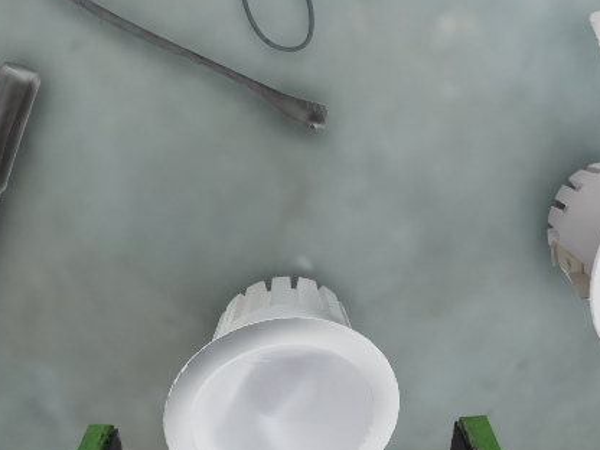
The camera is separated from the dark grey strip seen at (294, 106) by 17.5 cm.
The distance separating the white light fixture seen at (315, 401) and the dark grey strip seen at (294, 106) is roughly 9.3 cm.
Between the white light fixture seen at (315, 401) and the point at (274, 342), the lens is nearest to the point at (274, 342).
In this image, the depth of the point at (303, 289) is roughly 18.8 cm.
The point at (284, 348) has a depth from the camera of 15.5 cm.
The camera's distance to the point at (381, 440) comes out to 15.8 cm.
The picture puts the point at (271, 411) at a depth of 16.9 cm.
